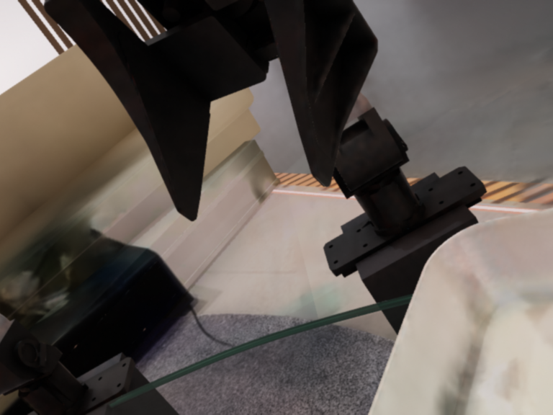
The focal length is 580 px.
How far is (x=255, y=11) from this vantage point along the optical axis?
300 millimetres

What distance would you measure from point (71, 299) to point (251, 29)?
1.595 metres

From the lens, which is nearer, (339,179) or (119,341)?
(339,179)

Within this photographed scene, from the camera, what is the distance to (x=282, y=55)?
0.788ft

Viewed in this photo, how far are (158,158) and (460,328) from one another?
0.989ft

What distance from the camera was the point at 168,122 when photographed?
0.294 metres

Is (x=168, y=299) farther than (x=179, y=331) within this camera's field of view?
Yes

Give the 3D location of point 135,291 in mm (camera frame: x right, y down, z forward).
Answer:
(-411, 243, 1692)

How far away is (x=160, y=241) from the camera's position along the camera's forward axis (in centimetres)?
176.9

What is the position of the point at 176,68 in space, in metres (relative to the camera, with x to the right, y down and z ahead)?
(-0.054, -0.075, 0.313)

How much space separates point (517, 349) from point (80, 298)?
147.5 cm

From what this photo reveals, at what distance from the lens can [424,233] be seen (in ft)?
2.150

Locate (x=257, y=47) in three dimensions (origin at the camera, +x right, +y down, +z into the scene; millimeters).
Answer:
(-10, -84, 308)

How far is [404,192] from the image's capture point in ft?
2.184

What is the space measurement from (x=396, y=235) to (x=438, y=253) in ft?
0.643

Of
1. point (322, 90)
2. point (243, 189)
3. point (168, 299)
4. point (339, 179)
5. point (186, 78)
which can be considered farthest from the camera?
point (243, 189)

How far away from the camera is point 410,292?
2.163 feet

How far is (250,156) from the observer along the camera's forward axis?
2.030 metres

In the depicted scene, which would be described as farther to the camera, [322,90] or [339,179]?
[339,179]

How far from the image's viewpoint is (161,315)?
5.725 feet

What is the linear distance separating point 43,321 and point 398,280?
1.372 metres

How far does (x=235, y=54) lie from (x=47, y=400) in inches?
23.77

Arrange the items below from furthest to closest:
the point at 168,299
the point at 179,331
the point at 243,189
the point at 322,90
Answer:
the point at 243,189
the point at 168,299
the point at 179,331
the point at 322,90
